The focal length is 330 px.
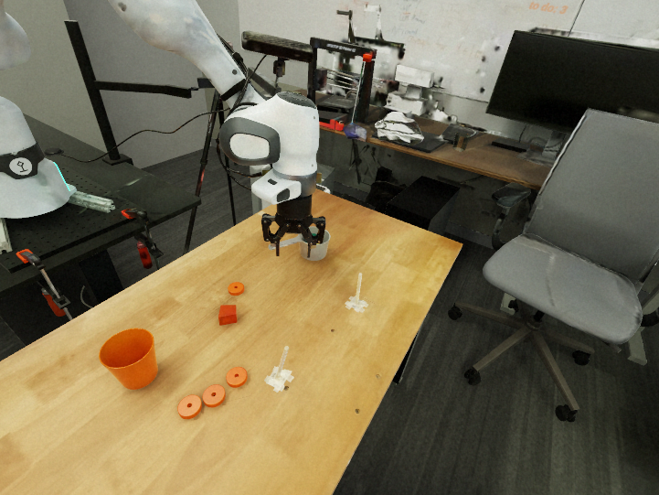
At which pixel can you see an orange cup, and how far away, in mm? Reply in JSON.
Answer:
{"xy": [126, 346], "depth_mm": 576}

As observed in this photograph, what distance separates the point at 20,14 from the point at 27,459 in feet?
6.55

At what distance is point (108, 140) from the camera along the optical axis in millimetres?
1080

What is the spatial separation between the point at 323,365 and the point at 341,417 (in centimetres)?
10.4

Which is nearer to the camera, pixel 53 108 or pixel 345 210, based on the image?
pixel 345 210

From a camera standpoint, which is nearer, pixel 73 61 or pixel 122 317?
pixel 122 317

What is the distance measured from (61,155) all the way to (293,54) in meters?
0.90

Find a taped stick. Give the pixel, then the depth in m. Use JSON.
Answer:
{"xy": [278, 371], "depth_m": 0.585}

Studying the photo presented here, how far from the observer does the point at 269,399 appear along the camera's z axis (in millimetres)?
572

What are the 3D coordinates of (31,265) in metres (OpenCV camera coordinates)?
(-0.638, 0.040, 0.709)

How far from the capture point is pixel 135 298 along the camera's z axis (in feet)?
2.39

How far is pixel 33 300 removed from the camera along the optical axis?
1.47m

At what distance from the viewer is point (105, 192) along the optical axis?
947mm

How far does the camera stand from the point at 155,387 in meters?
0.57

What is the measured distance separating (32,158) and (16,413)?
52.4cm

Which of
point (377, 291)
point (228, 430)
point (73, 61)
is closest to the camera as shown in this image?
point (228, 430)

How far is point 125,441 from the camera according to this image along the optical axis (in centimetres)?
50.2

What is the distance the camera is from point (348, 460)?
50.5 centimetres

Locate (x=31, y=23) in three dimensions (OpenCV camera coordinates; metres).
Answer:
(-1.408, -1.057, 1.574)
